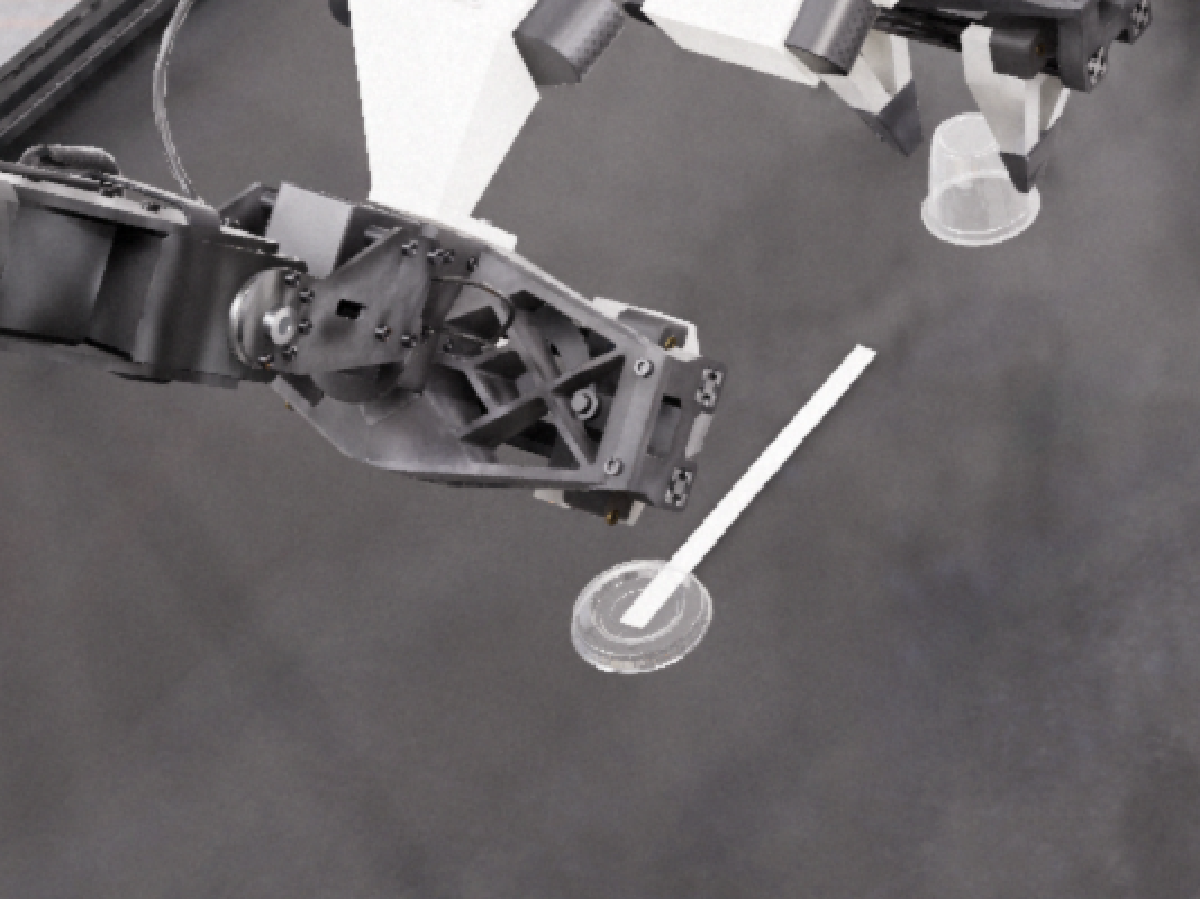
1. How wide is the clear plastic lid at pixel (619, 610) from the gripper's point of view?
roughly 4.6 centimeters
